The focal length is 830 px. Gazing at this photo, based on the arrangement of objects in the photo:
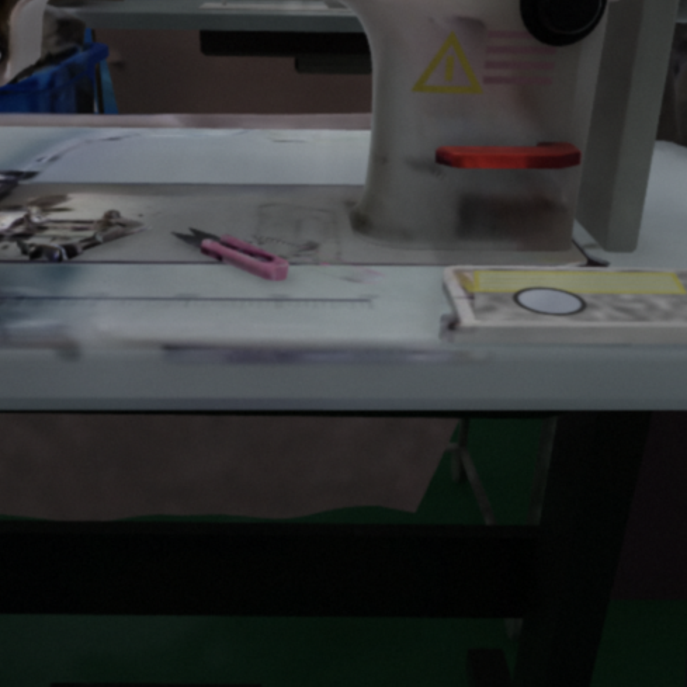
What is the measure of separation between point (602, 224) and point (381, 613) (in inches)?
20.43

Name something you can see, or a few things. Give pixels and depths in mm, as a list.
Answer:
- pink thread snips (232, 253): 508 mm
- red sewing machine lever (503, 159): 492 mm
- flat rectangular box (617, 308): 444 mm

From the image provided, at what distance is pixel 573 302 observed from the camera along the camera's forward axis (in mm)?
450

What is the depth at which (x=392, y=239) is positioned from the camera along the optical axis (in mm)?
550

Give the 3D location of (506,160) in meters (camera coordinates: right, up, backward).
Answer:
(0.096, 0.107, -0.492)

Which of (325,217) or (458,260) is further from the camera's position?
(325,217)

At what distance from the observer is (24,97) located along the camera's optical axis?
150.4 centimetres

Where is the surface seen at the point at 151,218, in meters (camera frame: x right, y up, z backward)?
(-0.138, 0.089, -0.590)

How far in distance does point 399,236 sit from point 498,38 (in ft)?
0.44

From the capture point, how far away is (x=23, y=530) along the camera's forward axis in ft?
2.74

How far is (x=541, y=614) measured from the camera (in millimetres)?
837

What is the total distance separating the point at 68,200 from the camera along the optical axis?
2.048ft

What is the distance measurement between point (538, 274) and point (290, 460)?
0.73 meters

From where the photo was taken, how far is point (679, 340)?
430 mm

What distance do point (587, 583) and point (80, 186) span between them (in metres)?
0.57

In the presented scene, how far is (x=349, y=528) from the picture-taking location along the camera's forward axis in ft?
2.81

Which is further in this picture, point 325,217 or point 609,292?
point 325,217

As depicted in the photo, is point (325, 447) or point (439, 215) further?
point (325, 447)
